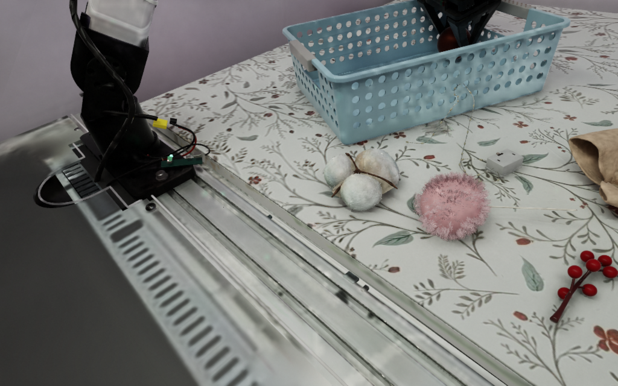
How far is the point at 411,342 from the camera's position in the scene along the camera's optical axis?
255 mm

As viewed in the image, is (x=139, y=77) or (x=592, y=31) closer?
(x=139, y=77)

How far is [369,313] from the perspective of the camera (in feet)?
0.920

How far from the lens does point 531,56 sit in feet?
1.454

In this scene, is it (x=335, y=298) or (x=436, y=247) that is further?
(x=436, y=247)

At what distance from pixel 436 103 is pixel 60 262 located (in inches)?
16.12

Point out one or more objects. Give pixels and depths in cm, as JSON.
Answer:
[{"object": "blue plastic basket", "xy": [384, 108], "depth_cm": 42.2}, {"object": "white cotton flower decoration", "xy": [358, 188], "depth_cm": 33.6}, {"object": "red berry sprig", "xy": [573, 269], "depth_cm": 25.6}, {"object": "pink pompom ball", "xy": [457, 209], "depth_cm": 29.2}]

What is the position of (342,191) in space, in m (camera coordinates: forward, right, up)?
(0.344, 0.030, 0.001)

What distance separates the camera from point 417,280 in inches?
11.34

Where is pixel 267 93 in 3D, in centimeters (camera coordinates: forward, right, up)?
(57.8, -6.2, 14.8)

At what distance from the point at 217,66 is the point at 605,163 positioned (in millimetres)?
623

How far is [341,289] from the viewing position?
295mm

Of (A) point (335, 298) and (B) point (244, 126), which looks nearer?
(A) point (335, 298)

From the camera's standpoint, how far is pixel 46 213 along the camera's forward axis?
400 mm

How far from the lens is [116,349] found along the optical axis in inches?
10.57

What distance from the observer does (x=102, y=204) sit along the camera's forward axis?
0.400 meters

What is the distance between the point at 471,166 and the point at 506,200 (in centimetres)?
5.5

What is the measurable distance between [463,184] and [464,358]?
126 millimetres
